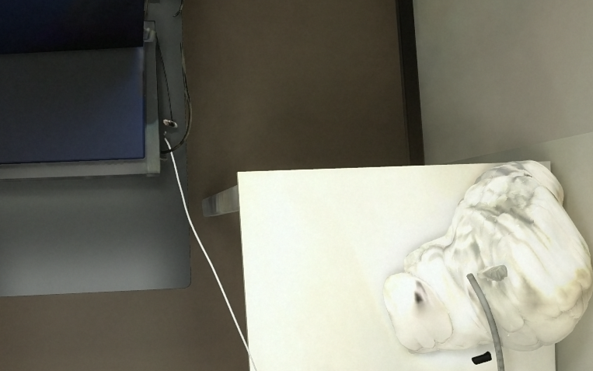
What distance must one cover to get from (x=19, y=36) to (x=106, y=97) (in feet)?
0.738

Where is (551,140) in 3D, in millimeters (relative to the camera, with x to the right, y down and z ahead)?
(640, -112, 1910)

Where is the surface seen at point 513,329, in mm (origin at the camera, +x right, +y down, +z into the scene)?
(477, 317, 1645)

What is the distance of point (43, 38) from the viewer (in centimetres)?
161.5

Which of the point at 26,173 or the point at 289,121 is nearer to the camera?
the point at 26,173

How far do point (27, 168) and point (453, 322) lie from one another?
1033mm

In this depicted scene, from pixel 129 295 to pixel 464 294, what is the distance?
1.268 meters

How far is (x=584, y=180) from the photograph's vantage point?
1.783 metres

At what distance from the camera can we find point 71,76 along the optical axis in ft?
5.477

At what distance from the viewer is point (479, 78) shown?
2.257m

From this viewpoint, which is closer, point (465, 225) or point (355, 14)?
point (465, 225)

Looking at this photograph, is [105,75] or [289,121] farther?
[289,121]

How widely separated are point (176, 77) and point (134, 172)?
282 millimetres

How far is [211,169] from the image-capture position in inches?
103.05

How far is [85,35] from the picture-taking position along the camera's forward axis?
5.356ft

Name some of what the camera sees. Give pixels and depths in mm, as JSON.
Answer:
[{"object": "laptop", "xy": [74, 88], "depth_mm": 1669}]

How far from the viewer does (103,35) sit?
1.644 meters

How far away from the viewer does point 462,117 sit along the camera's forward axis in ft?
7.782
